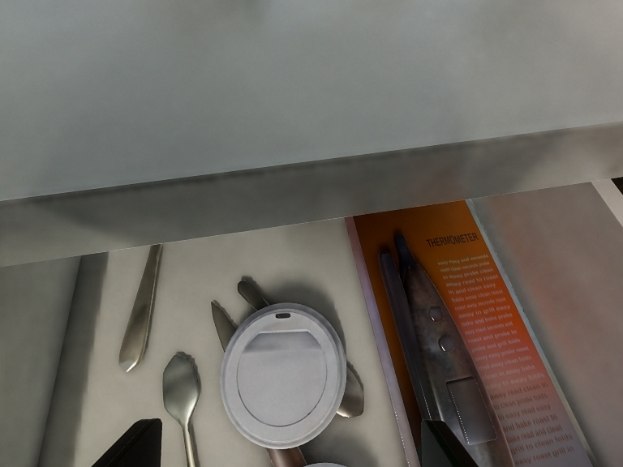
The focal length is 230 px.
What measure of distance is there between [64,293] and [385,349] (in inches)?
10.51

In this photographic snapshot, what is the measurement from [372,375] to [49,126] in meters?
0.217

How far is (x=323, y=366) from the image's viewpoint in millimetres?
156

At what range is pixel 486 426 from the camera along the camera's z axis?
0.146 m

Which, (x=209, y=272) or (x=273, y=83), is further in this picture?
(x=209, y=272)

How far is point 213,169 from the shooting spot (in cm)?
6.1

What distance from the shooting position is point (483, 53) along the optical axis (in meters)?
0.079

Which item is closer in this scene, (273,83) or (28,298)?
(273,83)

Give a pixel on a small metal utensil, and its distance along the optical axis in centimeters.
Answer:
(182, 370), 17.4 centimeters

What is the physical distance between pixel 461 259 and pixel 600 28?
15.7 cm

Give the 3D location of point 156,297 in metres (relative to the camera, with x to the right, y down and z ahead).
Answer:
(-0.134, 0.055, 0.197)

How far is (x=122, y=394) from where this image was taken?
0.562 ft

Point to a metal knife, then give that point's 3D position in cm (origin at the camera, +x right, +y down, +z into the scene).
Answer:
[139,311], at (-14.1, 6.4, 18.8)

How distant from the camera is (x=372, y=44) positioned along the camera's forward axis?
80mm

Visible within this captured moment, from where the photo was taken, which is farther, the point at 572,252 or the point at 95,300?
the point at 95,300

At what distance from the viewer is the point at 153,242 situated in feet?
0.302

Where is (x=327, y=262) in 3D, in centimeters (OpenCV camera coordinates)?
(1.4, 2.6, 20.8)

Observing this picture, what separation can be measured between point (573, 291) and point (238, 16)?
24.9 cm

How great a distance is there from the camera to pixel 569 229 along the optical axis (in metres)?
0.153
